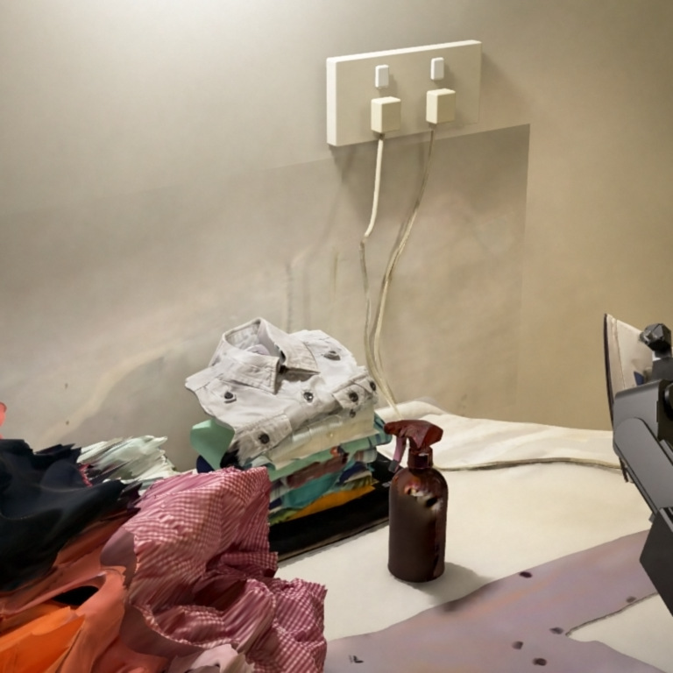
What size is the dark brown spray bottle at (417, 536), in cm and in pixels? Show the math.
Physical size ~ 14.3 cm
Opposite edges: (416, 582), (419, 470)
Size in the image = sqrt((419 - 416)**2 + (582 - 470)**2) = 112 px
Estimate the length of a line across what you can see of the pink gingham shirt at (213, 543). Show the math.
Physical size ~ 16.7 cm
Opposite edges: (213, 471), (213, 647)
Size in the image = 647 - 471 = 176 px
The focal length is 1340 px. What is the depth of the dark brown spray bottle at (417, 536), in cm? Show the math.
Distance from the camera = focal length * physical size / size in the image = 1340 * 14.3 / 112 = 171.1 cm
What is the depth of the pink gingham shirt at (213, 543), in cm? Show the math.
Distance from the camera = focal length * physical size / size in the image = 1340 * 16.7 / 176 = 127.1 cm
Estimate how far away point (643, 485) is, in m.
1.48
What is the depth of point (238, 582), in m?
1.25
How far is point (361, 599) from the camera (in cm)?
161.0
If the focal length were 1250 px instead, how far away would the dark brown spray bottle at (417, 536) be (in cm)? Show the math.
Distance from the camera = focal length * physical size / size in the image = 1250 * 14.3 / 112 = 159.6 cm
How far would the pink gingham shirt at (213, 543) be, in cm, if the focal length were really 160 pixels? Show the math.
Distance from the camera = focal length * physical size / size in the image = 160 * 16.7 / 176 = 15.2 cm
